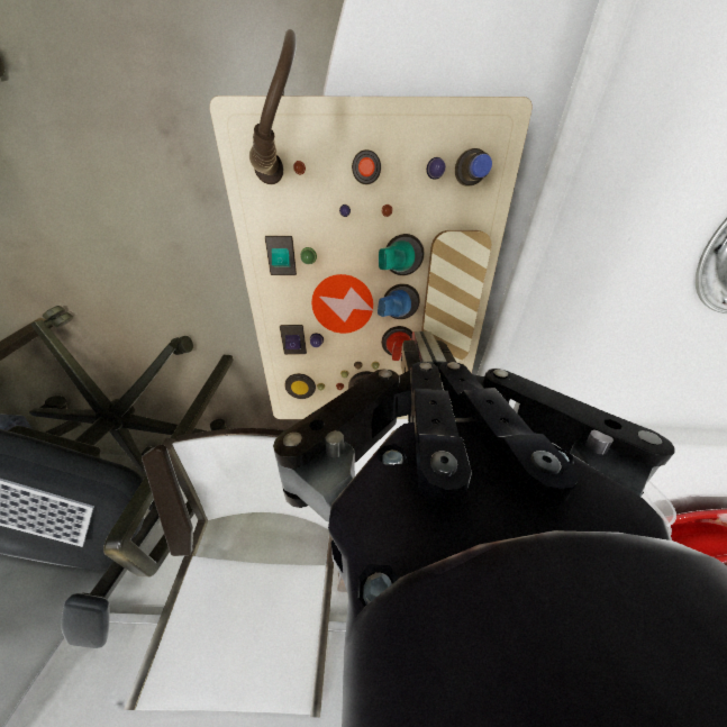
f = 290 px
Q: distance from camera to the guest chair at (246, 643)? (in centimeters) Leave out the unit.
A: 79.6
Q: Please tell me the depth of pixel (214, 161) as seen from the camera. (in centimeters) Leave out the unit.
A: 77.1
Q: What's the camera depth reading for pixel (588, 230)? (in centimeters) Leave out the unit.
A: 18.1
